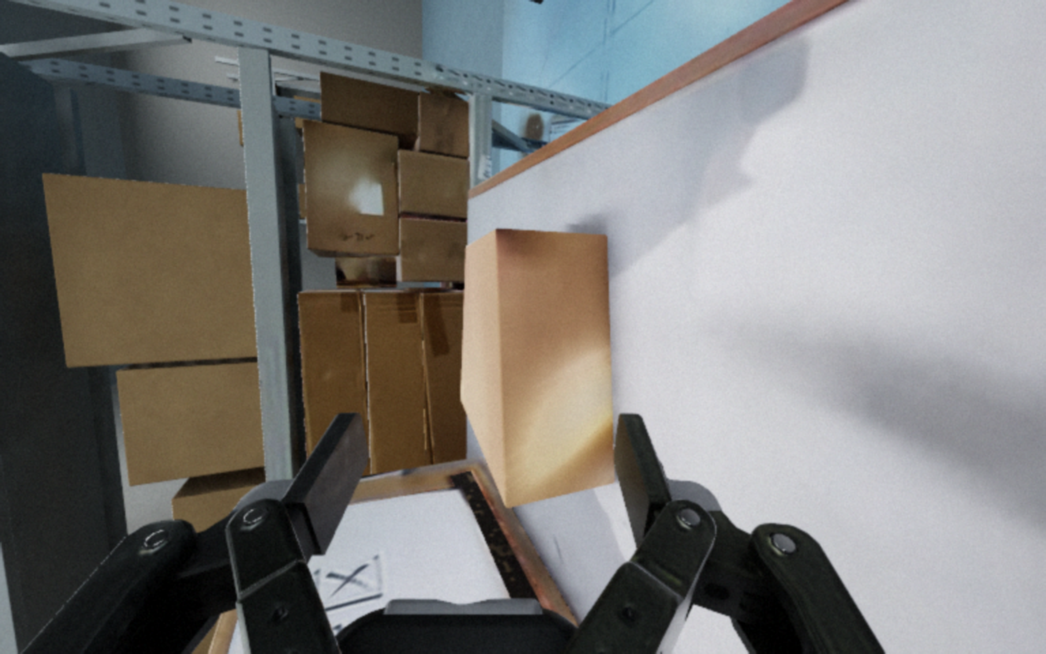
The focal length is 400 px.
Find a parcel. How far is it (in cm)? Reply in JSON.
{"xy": [523, 435], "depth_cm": 25.6}
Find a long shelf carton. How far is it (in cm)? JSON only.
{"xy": [384, 350], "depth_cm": 98.2}
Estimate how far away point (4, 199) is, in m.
0.82
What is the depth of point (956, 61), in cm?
11.9
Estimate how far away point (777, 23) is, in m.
0.17
